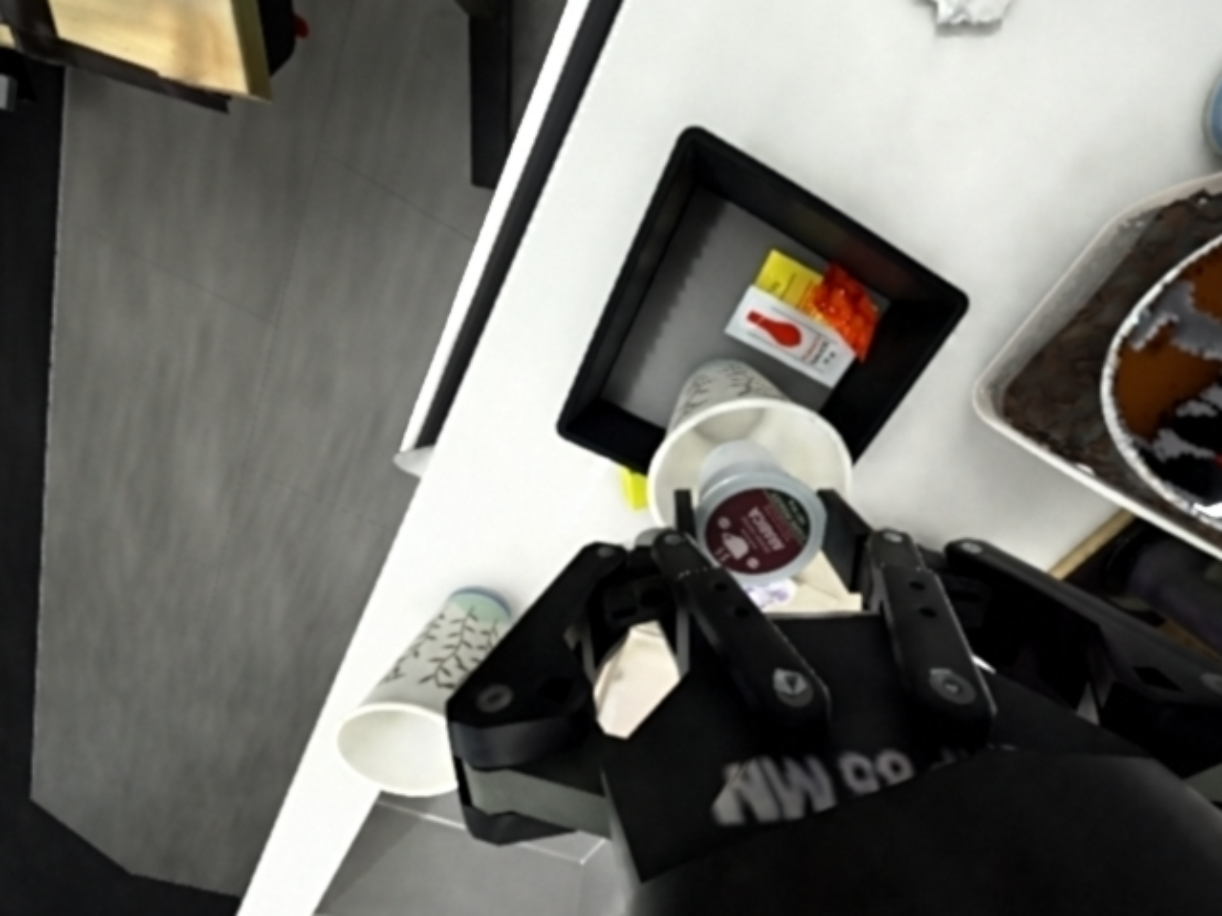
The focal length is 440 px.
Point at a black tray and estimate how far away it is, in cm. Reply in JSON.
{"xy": [654, 333], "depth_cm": 28.3}
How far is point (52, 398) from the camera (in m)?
1.186
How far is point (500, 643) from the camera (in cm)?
8.5
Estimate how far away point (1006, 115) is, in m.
0.239
